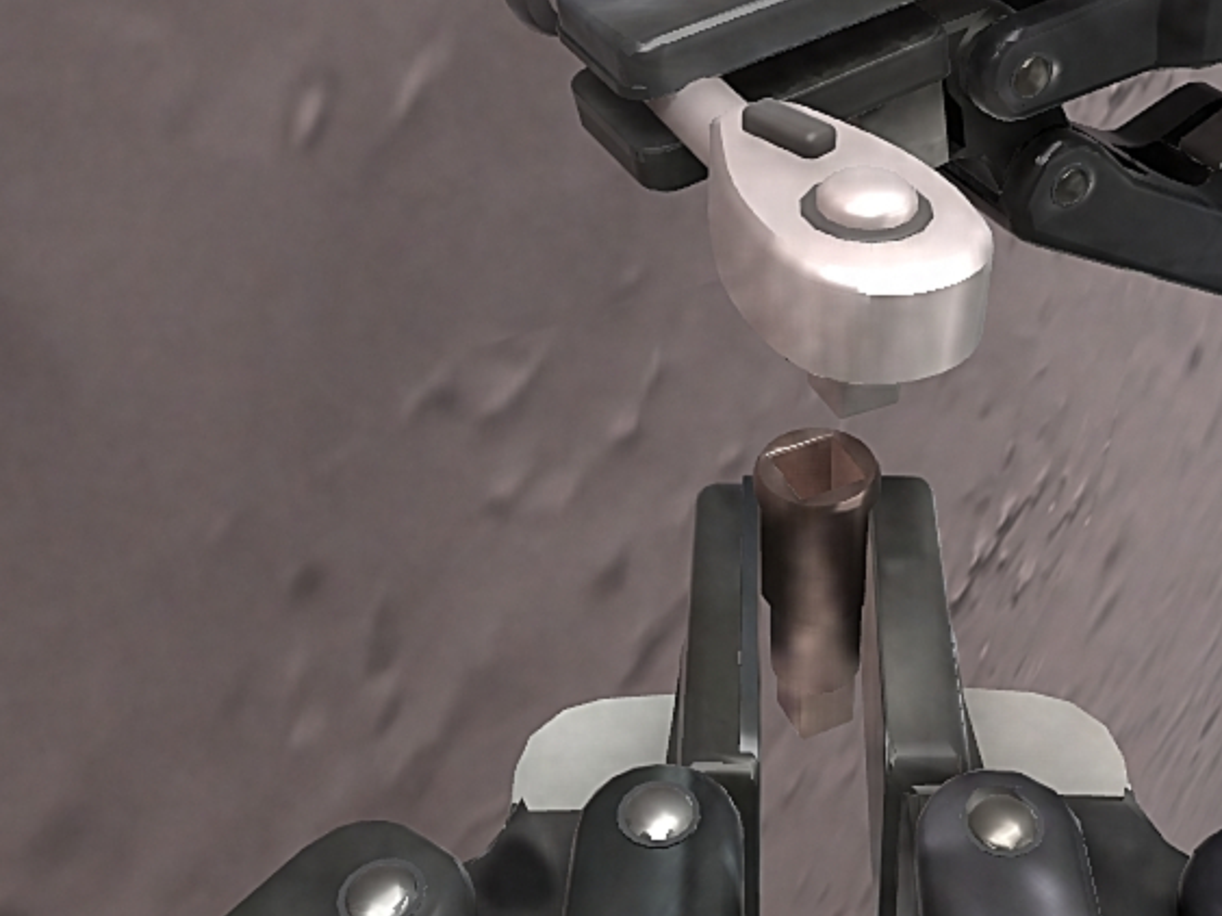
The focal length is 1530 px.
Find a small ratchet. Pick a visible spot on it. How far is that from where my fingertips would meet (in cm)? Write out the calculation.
Where the fingertips would meet: at (810, 556), depth ≈ 15.2 cm
Small ratchet: at (886, 270), depth ≈ 11.8 cm
Forward = object depth − fingertip depth = 11.8 − 15.2 = -3.4 cm
Right of the fingertips ≈ 0.5 cm
Down from the fingertips ≈ -2.8 cm
Straight-line distance = √(forward² + right² + down²) = √((-3.4)² + 0.5² + (-2.8)²) = 4.4 cm
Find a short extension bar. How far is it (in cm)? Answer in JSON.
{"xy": [802, 524], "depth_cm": 13.8}
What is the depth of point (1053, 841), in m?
0.11
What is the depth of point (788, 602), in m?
0.14
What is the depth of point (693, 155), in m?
0.16
